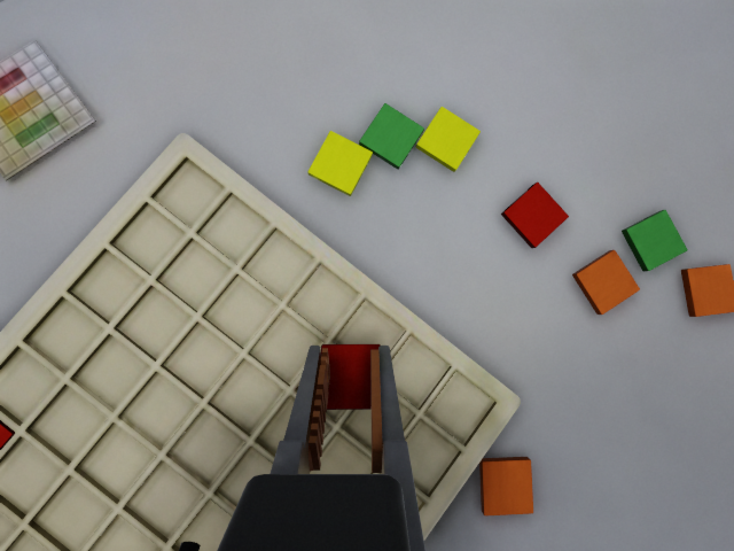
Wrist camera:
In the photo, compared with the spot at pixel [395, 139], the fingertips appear lower.
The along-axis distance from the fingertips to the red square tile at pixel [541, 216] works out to 7.2 centimetres.
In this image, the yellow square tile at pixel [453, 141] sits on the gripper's right.
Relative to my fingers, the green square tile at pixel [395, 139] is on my right.
